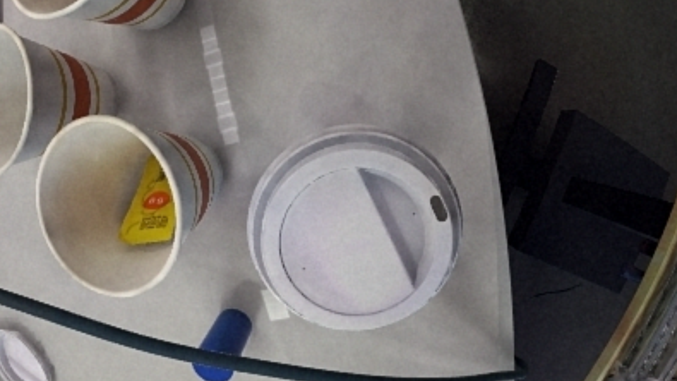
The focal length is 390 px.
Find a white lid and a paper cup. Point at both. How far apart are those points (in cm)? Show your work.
White lid: pixel (311, 241), depth ≈ 15.0 cm
Paper cup: pixel (89, 217), depth ≈ 20.3 cm
Offset across the image ≈ 13.5 cm
Depth offset = 20.3 − 15.0 = 5.3 cm
Straight-line distance = √(offset across the image² + depth offset²) = √(13.5² + 5.3²) = 14.5 cm
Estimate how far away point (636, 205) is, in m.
0.669
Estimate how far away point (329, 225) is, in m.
0.149
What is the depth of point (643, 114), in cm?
110.8
